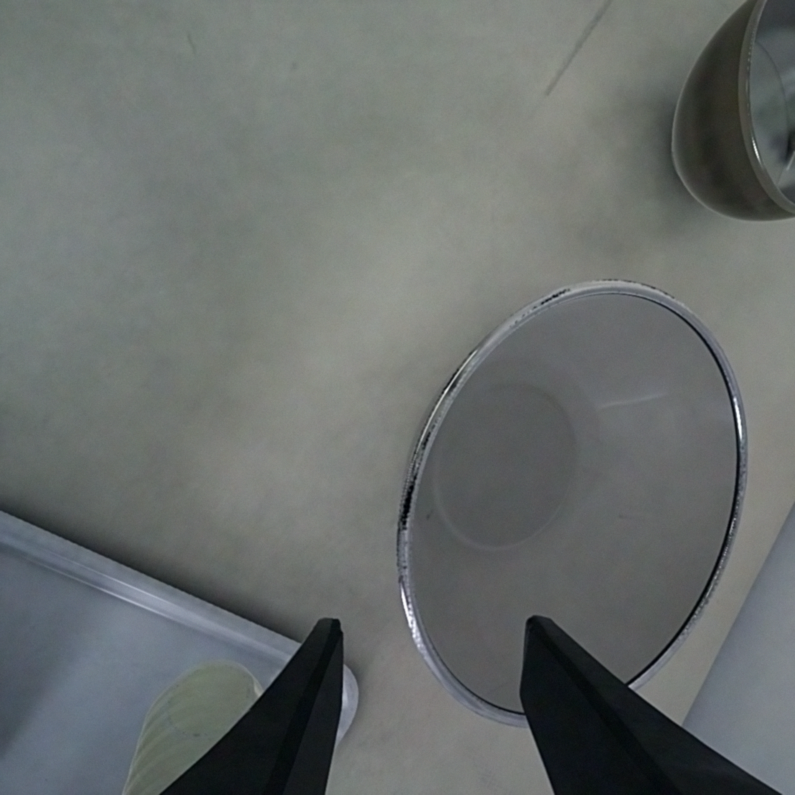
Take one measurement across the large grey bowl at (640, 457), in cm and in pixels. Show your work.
Physical size ≈ 21.3 cm
Opposite edges: (496, 721), (642, 283)
Size in pixels = √((642 - 496)² + (721 - 283)²) = 462 px
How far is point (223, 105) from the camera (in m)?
0.177
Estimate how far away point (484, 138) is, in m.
0.226
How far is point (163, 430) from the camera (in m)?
0.182
